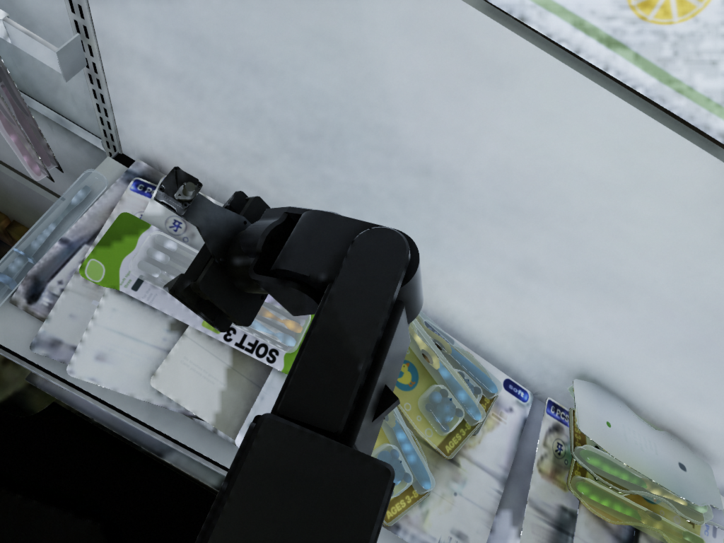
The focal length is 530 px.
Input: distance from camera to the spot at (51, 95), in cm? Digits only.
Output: 67.9
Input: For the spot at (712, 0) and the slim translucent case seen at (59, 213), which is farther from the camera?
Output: slim translucent case seen at (59, 213)
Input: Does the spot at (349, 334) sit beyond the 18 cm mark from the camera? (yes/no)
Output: yes
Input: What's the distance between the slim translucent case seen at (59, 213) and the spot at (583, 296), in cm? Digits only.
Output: 59.0
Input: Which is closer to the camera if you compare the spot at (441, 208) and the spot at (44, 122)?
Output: spot at (441, 208)
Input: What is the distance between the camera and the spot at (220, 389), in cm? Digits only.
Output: 55.2
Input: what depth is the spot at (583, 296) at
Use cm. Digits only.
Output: 50.9
